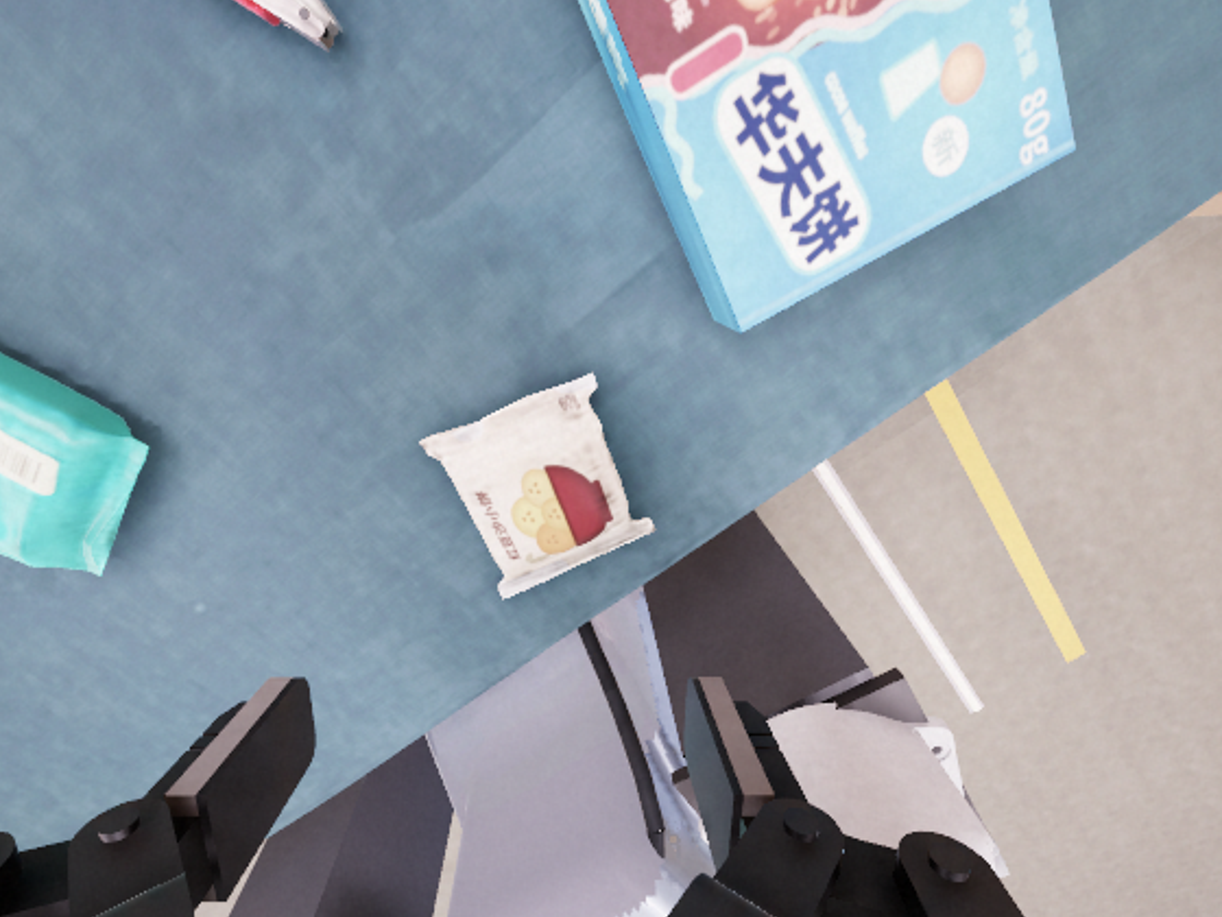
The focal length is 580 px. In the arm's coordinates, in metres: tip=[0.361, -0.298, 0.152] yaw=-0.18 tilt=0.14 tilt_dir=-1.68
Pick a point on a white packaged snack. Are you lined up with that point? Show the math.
White packaged snack: at (511, 468)
Spot straight below the gripper: (534, 460)
Offset right in the picture ≈ -0.011 m
Offset up in the picture ≈ -0.004 m
Picture right, in the arm's axes = (cos(yaw), sin(yaw)) = (cos(-0.18), sin(-0.18)) = (0.984, -0.179)
Picture up, in the arm's axes = (-sin(yaw), cos(yaw)) = (0.179, 0.984)
Move = offset right × picture right + offset up × picture up = -0.011 × (0.984, -0.179) + (-0.004) × (0.179, 0.984) = (-0.012, -0.002) m
New position = tip + move = (0.361, -0.298) + (-0.012, -0.002) = (0.349, -0.300) m
Distance to move = √((-0.012)² + (-0.002)²) = 0.012 m
Lined up (within 0.02 m)? 0.012 < 0.02, so yes
